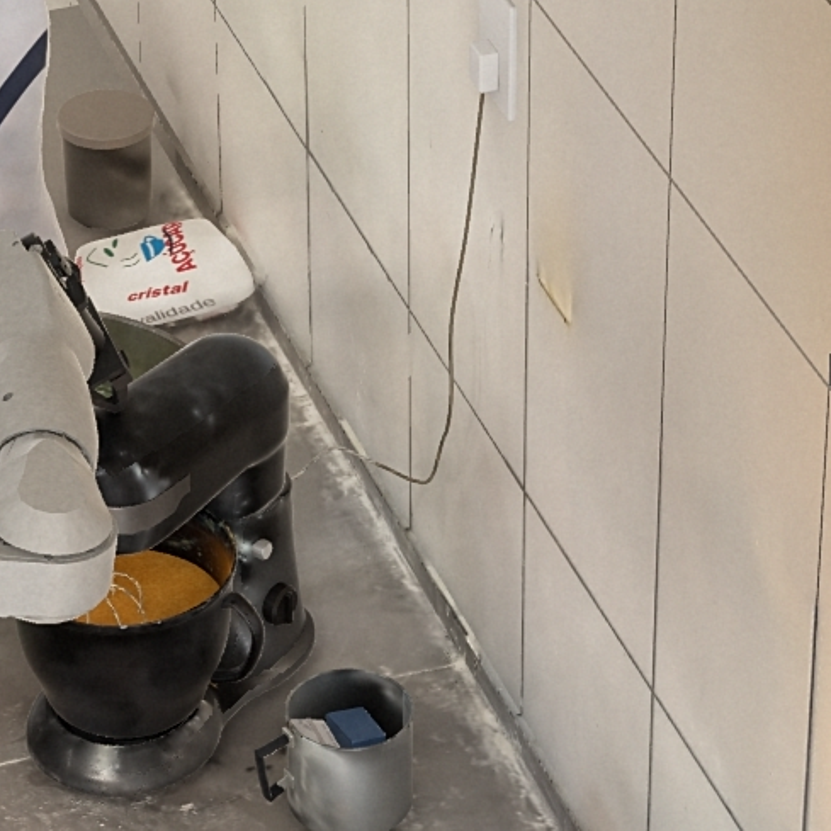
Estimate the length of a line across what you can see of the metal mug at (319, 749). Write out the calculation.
Actual span ≈ 15.6 cm
Endpoints: (253, 749), (412, 749)
Span in pixels = 412 − 253 = 159 px
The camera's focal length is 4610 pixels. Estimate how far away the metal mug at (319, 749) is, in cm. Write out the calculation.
Depth = focal length × actual span / span in pixels = 4610 × 15.6 / 159 = 452.3 cm
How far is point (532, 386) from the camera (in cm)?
429.8
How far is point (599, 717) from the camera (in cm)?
429.8
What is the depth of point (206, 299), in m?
5.18
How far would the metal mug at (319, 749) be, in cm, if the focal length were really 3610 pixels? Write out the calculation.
Depth = focal length × actual span / span in pixels = 3610 × 15.6 / 159 = 354.2 cm
